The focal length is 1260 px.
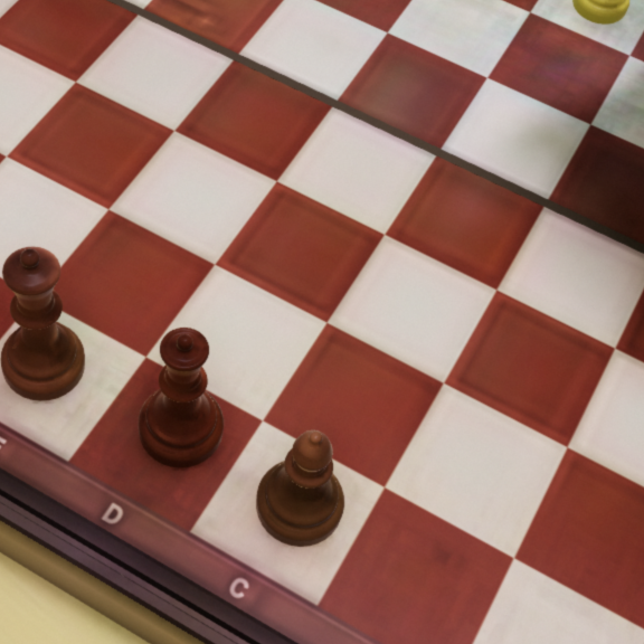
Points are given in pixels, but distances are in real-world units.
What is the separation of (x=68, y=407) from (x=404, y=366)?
64mm

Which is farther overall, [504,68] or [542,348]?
[504,68]

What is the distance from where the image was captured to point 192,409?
0.721ft

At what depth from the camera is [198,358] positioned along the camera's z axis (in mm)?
206

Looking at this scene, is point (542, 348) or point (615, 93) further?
point (615, 93)

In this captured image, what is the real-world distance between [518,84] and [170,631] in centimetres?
14.7

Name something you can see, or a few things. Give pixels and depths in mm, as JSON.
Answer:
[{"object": "dark king", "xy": [41, 365], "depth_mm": 226}]

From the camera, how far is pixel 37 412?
230 mm

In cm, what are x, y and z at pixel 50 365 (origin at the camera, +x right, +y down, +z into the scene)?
(-4.9, 0.8, 22.6)

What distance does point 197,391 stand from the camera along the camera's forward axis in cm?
21.4

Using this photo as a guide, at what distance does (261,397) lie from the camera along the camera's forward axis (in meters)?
0.237

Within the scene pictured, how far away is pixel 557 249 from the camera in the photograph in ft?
0.868

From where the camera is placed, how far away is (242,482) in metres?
0.228

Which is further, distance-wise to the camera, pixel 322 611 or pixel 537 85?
pixel 537 85

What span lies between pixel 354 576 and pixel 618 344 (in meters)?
0.074

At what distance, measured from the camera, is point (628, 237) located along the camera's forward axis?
26.8 centimetres

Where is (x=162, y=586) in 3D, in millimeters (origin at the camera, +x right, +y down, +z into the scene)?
(-27, 45, 215)

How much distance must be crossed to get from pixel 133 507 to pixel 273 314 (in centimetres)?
4.9
